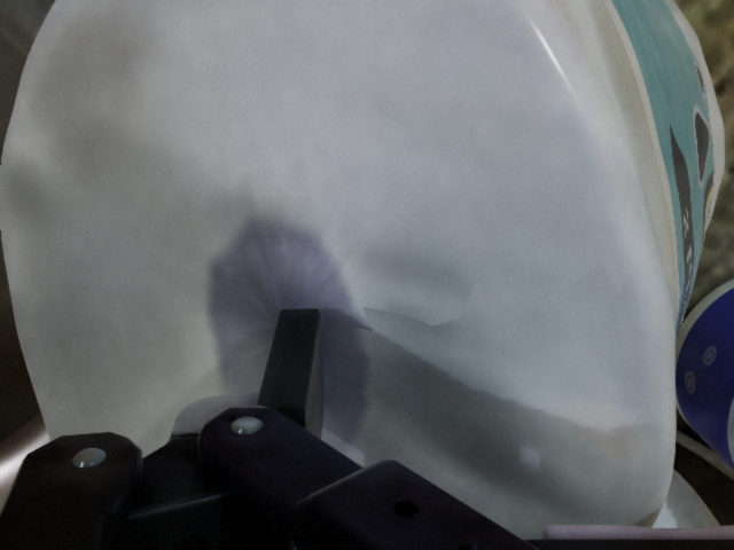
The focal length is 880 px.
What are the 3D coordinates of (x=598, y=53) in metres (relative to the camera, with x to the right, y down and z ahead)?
(0.040, -0.039, 0.154)

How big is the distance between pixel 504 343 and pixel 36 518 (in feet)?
0.258

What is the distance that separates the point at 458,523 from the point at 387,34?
82 millimetres

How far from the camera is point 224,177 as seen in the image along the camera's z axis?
15.7 centimetres

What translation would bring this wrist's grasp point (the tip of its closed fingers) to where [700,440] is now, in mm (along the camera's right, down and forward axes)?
(154, 85, 332)

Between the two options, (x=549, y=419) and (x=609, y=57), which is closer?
(x=549, y=419)

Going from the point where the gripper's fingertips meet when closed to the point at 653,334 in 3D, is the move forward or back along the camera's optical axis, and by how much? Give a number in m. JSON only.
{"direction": "back", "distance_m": 0.032}

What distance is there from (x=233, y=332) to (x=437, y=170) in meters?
0.051

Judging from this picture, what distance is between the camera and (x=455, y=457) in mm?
154

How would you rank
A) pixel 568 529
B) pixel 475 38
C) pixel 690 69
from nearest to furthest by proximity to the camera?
pixel 568 529 → pixel 475 38 → pixel 690 69

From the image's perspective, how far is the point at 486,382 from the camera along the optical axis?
5.84 inches

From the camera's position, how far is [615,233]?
0.135m

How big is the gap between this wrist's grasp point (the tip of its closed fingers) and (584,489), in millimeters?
35

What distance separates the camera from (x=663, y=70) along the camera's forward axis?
8.48 inches

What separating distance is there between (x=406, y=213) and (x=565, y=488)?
0.053 m

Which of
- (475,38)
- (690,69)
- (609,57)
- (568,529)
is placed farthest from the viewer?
(690,69)

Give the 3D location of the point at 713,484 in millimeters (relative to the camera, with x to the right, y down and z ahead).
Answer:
(202, 122, 511)

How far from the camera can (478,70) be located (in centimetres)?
13.5

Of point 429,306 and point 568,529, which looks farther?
point 429,306

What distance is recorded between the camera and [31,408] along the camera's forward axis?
38.1 centimetres

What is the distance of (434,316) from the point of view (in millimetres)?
149

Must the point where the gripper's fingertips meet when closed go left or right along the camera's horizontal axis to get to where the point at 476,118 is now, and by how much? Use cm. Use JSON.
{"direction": "left", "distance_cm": 1.8}

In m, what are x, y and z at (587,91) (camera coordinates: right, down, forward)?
(0.034, -0.028, 0.134)

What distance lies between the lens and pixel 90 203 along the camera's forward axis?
0.169m

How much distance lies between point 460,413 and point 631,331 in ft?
0.107
